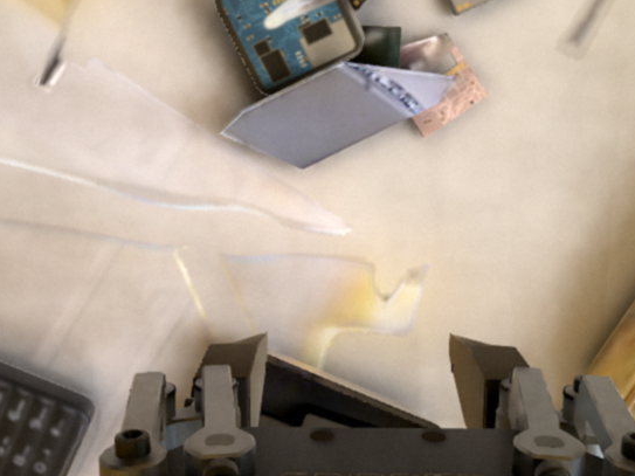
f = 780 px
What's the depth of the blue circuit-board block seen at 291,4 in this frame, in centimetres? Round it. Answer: 25 centimetres.
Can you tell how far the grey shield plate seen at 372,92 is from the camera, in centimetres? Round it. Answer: 27 centimetres.
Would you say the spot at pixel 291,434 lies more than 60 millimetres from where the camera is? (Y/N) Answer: Y.
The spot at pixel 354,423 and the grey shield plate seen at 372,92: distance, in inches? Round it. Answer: 5 inches.
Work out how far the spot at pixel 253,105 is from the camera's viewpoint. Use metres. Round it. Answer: 0.26 metres.
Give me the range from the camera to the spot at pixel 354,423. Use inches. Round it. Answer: 12 inches.
